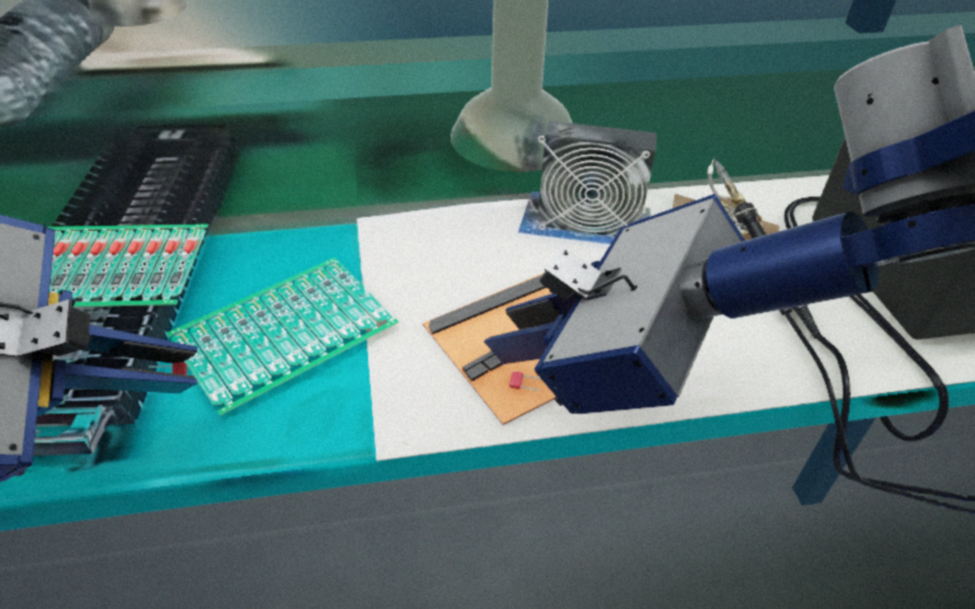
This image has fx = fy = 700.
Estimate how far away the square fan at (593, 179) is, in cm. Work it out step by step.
True span ≈ 11.2 cm
Edges: (588, 233), (599, 125)
Span in pixels = √((599 - 588)² + (233 - 125)²) = 109 px
Distance = focal length × true span / span in pixels = 700 × 11.2 / 109 = 71.9 cm
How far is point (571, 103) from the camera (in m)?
0.966
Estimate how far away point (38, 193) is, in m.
0.786
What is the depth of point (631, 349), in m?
0.390
